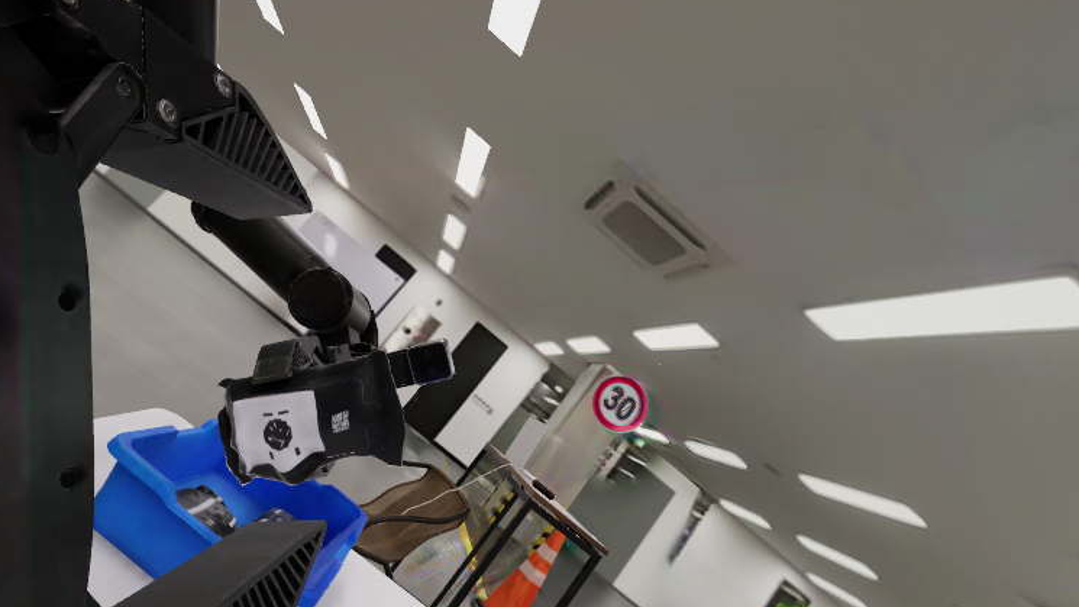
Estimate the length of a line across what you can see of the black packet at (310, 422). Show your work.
Real size ≈ 14.2 cm
Edge pixels: (221, 439), (402, 406)
Size in pixels = √((402 - 221)² + (439 - 406)²) = 184 px
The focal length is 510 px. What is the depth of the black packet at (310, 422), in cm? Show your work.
Distance = focal length × real size / size in pixels = 510 × 14.2 / 184 = 39.4 cm
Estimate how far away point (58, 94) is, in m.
0.10
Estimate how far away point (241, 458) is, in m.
0.38
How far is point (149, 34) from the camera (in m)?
0.10
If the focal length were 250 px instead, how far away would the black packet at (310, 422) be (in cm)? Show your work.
Distance = focal length × real size / size in pixels = 250 × 14.2 / 184 = 19.3 cm
